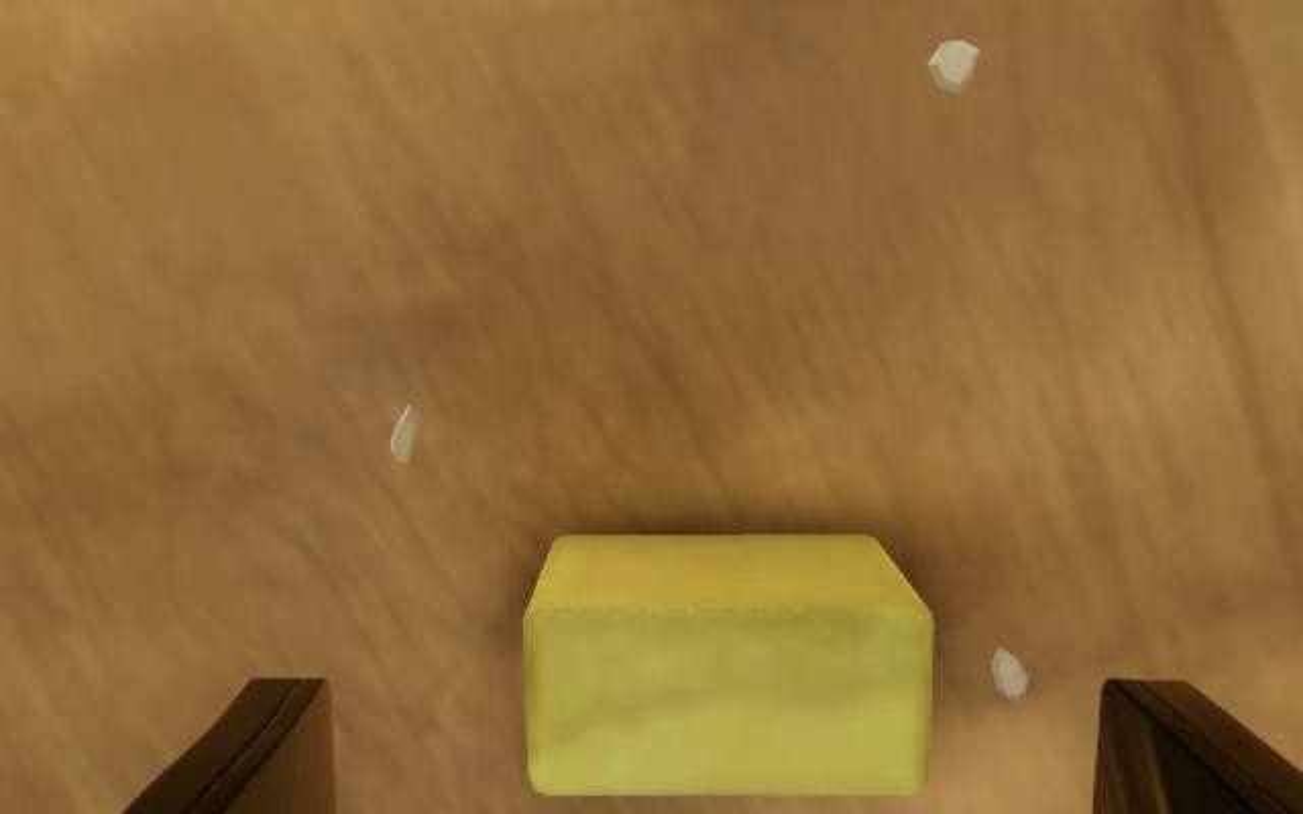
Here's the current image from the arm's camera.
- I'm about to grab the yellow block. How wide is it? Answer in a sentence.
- It measures about 37 millimeters.
